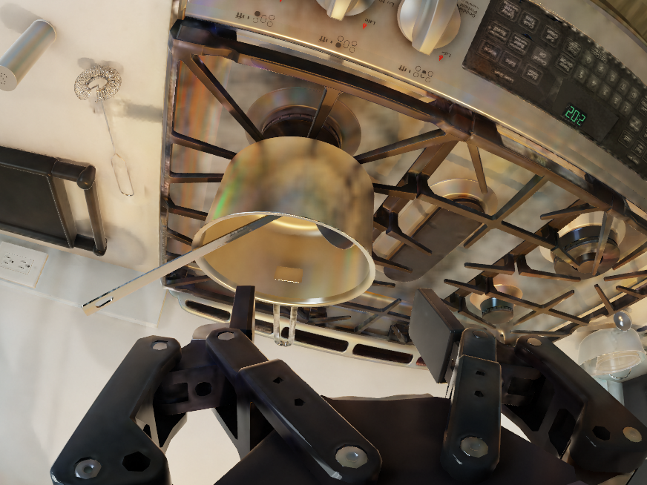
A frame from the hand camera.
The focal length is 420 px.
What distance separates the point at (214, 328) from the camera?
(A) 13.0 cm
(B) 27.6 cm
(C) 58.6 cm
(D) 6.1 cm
A
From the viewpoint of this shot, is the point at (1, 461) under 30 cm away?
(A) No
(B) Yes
A
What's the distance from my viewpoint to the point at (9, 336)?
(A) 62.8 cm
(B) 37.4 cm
A
